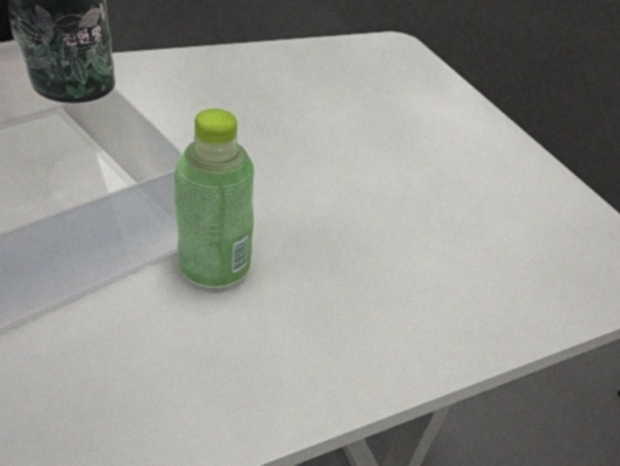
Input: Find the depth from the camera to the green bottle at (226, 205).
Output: 446 mm
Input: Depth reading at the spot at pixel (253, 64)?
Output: 813 mm
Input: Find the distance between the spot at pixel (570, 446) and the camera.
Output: 1320 mm
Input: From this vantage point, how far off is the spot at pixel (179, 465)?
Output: 396 mm
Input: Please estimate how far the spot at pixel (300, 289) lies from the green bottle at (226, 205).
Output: 118 mm
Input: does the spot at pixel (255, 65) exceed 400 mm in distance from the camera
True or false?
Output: True
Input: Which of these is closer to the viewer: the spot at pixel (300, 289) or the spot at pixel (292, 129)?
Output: The spot at pixel (300, 289)
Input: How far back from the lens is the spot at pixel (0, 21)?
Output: 1123 mm
